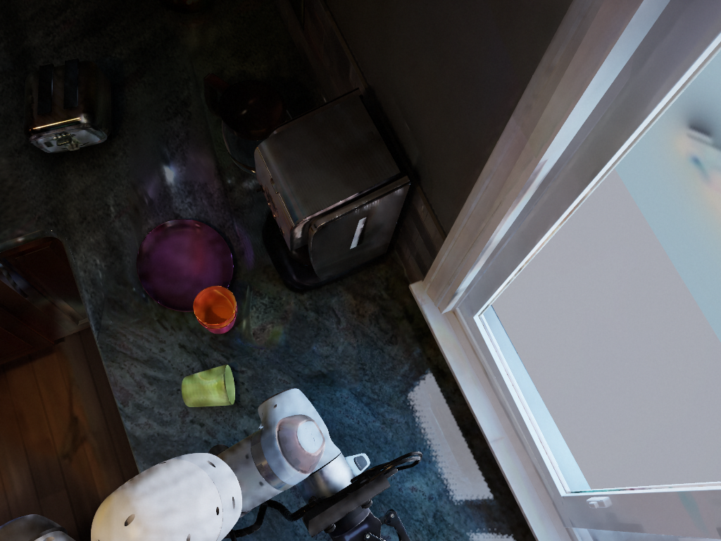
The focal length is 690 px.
If I'm looking through this camera, how far away is the spot at pixel column 431, row 286? Measure in m.
1.30 metres
Which of the purple plate at column 177, row 266 or the countertop appliance at column 339, row 175 is the shorter distance from the camera?
the countertop appliance
Report the depth value at the green plastic cup at column 215, row 385. Measure in m.
1.26 metres
I want to know how far the spot at pixel column 215, row 318 is from the camera. Measure in m.
1.34 metres
